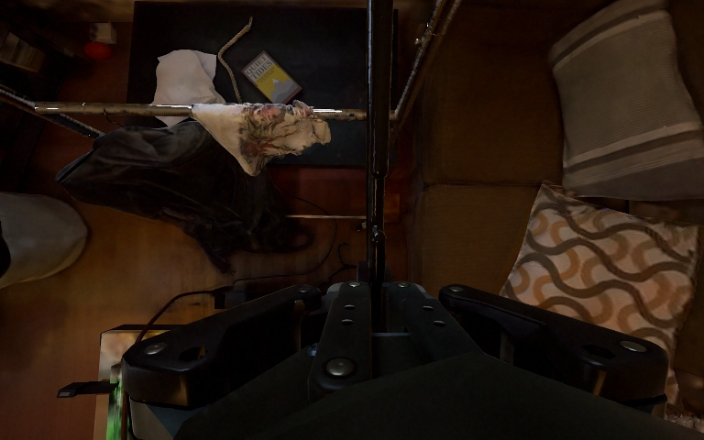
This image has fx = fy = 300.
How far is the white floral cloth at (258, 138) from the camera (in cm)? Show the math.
True span ≈ 24.8 cm
Edge pixels: (215, 140), (330, 135)
Span in the image = √((330 − 215)² + (140 − 135)²) = 115 px
Distance from the camera = focal length × true span ÷ span in the image = 300 × 24.8 ÷ 115 = 64.7 cm
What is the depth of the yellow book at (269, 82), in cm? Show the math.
True span ≈ 10.7 cm
Edge pixels: (260, 92), (283, 69)
Span in the image = √((283 − 260)² + (92 − 69)²) = 33 px
Distance from the camera = focal length × true span ÷ span in the image = 300 × 10.7 ÷ 33 = 97.3 cm
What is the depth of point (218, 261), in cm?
137.7
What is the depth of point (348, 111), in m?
0.564
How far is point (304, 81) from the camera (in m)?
0.999
